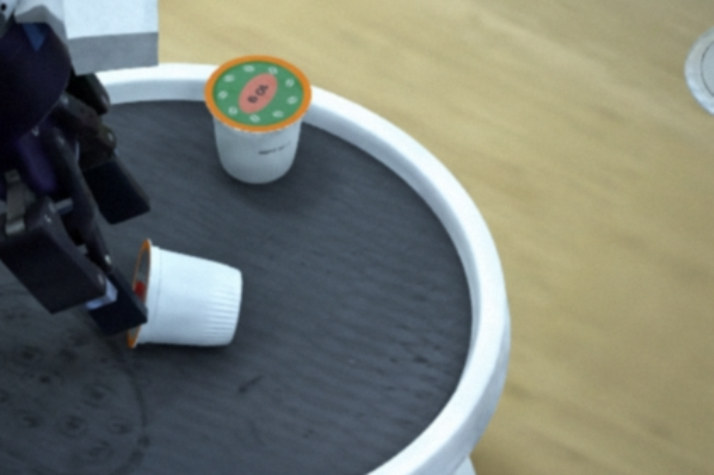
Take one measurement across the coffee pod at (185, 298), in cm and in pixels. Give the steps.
Actual span: about 4.0 cm
Edges: (181, 344), (190, 256)
Apparent span = sqrt((190 - 181)^2 + (344 - 256)^2) = 88 px
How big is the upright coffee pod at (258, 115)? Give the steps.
Actual span: about 6.0 cm
Edges: (258, 56), (258, 183)
Apparent span = 183 - 56 = 127 px
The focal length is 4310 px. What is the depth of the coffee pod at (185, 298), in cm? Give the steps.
Distance = focal length * actual span / apparent span = 4310 * 4.0 / 88 = 195.9 cm
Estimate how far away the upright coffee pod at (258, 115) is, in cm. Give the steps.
Distance = focal length * actual span / apparent span = 4310 * 6.0 / 127 = 203.6 cm
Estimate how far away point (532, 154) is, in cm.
231.0
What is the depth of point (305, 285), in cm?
199.9
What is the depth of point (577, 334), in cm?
221.9
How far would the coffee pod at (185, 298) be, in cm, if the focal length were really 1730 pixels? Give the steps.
Distance = focal length * actual span / apparent span = 1730 * 4.0 / 88 = 78.6 cm
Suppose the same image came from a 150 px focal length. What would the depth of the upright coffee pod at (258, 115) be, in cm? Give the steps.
Distance = focal length * actual span / apparent span = 150 * 6.0 / 127 = 7.1 cm
